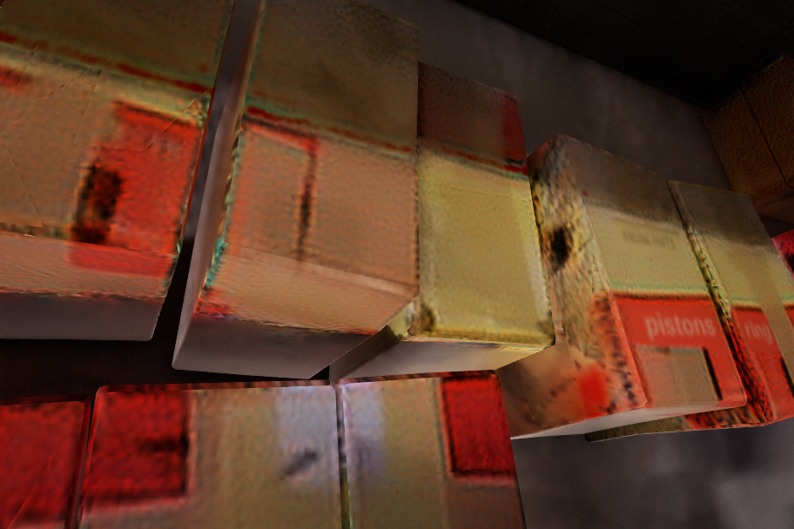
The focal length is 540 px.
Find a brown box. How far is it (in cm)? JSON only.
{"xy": [734, 125], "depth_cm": 53.6}
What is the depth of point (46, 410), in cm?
11.3
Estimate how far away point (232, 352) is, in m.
0.20
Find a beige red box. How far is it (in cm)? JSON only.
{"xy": [272, 296], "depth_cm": 15.7}
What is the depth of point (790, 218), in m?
0.55
